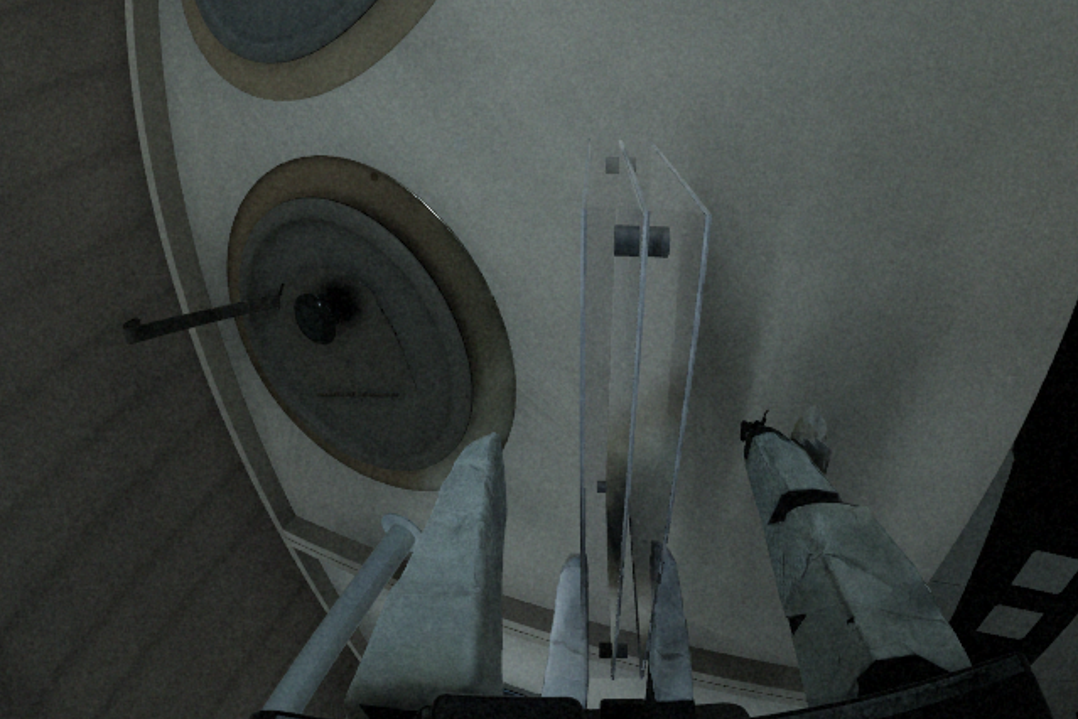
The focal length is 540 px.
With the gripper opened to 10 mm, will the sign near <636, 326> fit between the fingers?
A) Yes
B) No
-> B
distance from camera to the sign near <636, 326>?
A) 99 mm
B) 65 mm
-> A
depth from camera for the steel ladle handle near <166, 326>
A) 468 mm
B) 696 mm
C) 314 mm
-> C
